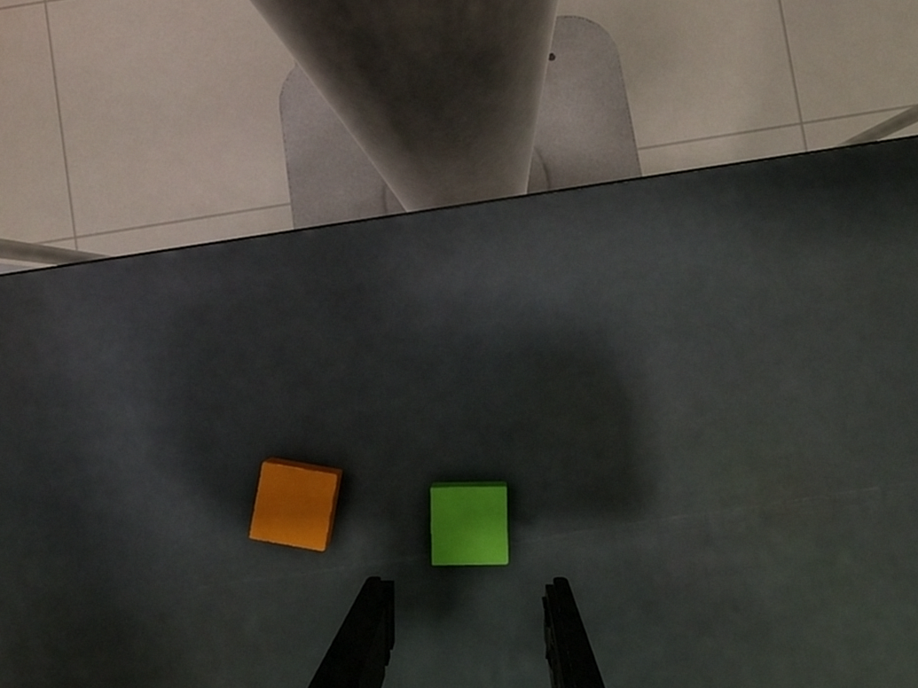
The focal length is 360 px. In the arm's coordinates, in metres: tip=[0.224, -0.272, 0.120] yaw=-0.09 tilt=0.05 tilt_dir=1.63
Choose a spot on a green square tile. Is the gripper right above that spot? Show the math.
Green square tile: at (473, 520)
Where the gripper would land: (474, 538)
Offset right in the picture ≈ -0.001 m
Offset up in the picture ≈ 0.006 m
Picture right, in the arm's axes = (cos(yaw), sin(yaw)) = (cos(-0.09), sin(-0.09)) = (0.996, -0.090)
Picture up, in the arm's axes = (-sin(yaw), cos(yaw)) = (0.090, 0.996)
Move = offset right * picture right + offset up * picture up = -0.001 * (0.996, -0.090) + 0.006 * (0.090, 0.996) = (0.000, 0.006) m
New position = tip + move = (0.224, -0.272) + (0.000, 0.006) = (0.224, -0.266) m
Length of the move = sqrt(0.000^2 + 0.006^2) = 0.006 m
Lined up (within 0.02 m)? 0.006 < 0.02, so yes
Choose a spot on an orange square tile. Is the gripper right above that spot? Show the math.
Orange square tile: at (281, 509)
Where the gripper would land: (474, 538)
Offset right in the picture ≈ -0.065 m
Offset up in the picture ≈ 0.010 m
Picture right, in the arm's axes = (cos(yaw), sin(yaw)) = (cos(-0.09), sin(-0.09)) = (0.996, -0.090)
Picture up, in the arm's axes = (-sin(yaw), cos(yaw)) = (0.090, 0.996)
Move = offset right * picture right + offset up * picture up = -0.065 * (0.996, -0.090) + 0.010 * (0.090, 0.996) = (-0.064, 0.016) m
New position = tip + move = (0.224, -0.272) + (-0.064, 0.016) = (0.160, -0.256) m
Length of the move = sqrt((-0.064)^2 + 0.016^2) = 0.066 m
Lined up (within 0.02 m)? 0.066 >= 0.02, so no
